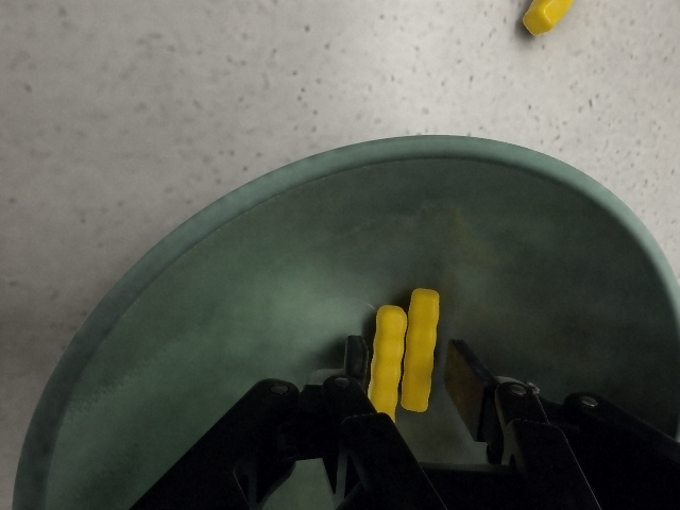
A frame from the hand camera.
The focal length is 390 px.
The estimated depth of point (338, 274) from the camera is 0.159 m.
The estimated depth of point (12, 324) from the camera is 0.143 m.
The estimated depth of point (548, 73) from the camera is 0.173 m.
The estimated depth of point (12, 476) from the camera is 0.156 m.
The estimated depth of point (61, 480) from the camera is 0.079 m.
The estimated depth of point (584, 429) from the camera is 0.112 m.
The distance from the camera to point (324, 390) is 0.116 m.
